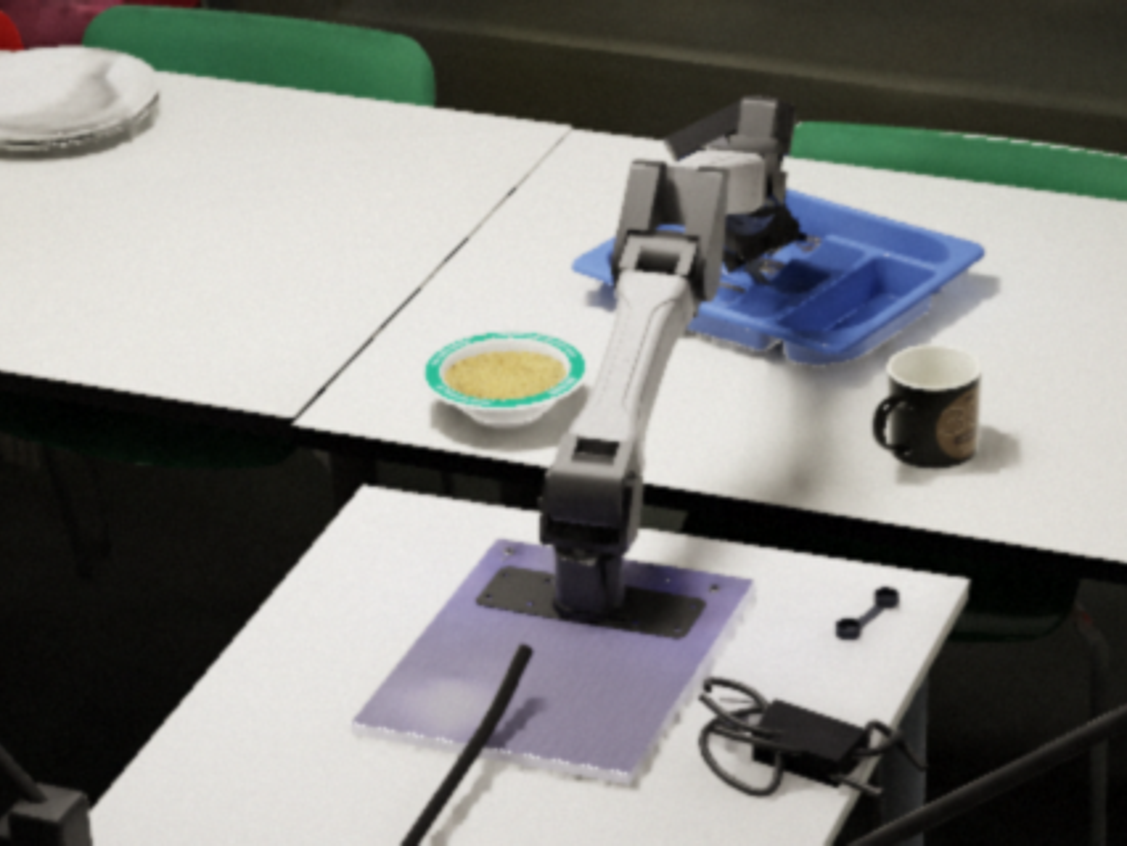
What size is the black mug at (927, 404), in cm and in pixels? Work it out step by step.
True size ≈ 12.4 cm
Opposite edges: (927, 346), (927, 467)
Size in pixels = 467 − 346 = 121 px
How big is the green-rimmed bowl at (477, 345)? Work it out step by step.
True size ≈ 16.2 cm
Opposite edges: (420, 379), (584, 379)
Size in pixels = 584 − 420 = 164 px
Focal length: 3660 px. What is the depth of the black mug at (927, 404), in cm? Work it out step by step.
Depth = focal length × true size / size in pixels = 3660 × 12.4 / 121 = 375.1 cm
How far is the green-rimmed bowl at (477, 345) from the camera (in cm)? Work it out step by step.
Depth = focal length × true size / size in pixels = 3660 × 16.2 / 164 = 361.5 cm
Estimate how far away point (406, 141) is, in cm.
424.9
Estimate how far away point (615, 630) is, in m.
3.23
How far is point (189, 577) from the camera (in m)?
4.83
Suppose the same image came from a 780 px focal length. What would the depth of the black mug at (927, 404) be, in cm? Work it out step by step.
Depth = focal length × true size / size in pixels = 780 × 12.4 / 121 = 79.9 cm
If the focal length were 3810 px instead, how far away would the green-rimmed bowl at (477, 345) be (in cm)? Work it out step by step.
Depth = focal length × true size / size in pixels = 3810 × 16.2 / 164 = 376.4 cm
